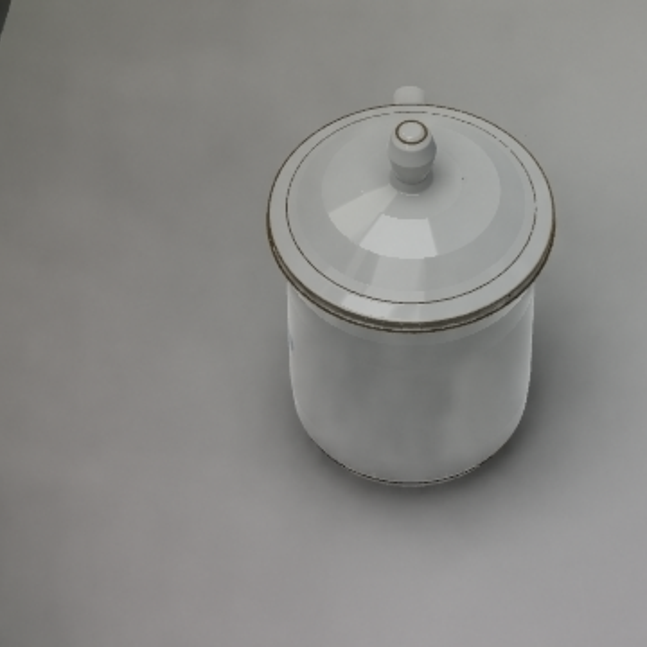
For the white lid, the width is 0.090 meters.
